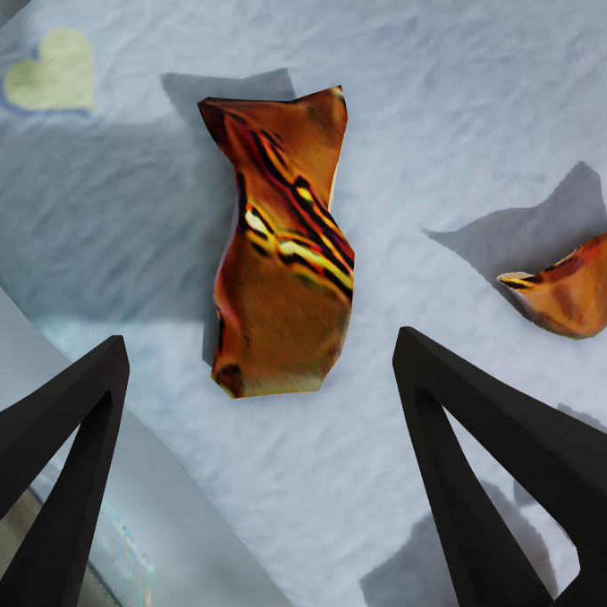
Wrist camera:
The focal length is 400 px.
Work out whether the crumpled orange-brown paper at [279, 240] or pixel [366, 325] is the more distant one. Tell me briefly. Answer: Pixel [366, 325] sits farther back.
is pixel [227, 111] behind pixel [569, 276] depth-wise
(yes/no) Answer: no
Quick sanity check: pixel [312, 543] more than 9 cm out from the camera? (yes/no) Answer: yes
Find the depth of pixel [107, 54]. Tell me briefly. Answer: Estimated at 14.9 cm.
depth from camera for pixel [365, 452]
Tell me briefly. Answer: About 17.1 cm from the camera.
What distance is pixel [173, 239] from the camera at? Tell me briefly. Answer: Estimated at 15.8 cm.
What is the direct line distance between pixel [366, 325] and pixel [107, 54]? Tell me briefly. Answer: I get 16.0 cm.
